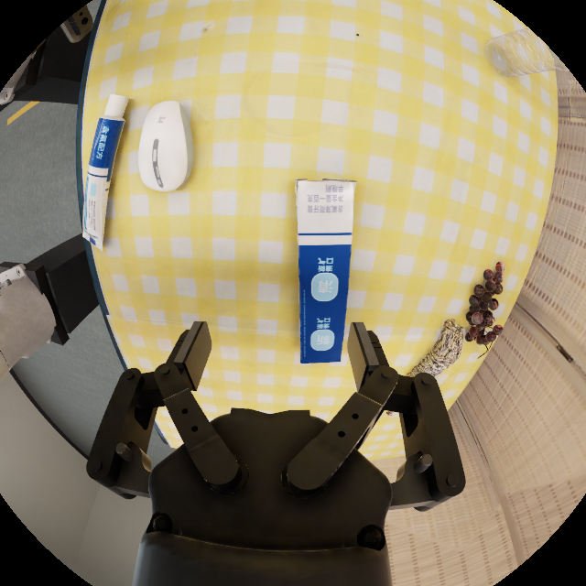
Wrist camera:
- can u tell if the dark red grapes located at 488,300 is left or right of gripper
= right
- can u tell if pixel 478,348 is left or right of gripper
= right
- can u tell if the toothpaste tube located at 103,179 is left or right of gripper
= left
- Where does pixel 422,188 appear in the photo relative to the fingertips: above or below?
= above
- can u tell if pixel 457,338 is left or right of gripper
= right
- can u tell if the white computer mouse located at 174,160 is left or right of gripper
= left
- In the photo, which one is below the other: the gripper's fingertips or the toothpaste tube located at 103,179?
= the gripper's fingertips
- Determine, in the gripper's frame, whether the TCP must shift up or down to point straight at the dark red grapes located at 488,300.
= down
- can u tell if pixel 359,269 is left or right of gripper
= right
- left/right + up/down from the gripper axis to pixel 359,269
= 0.090 m right, 0.026 m down
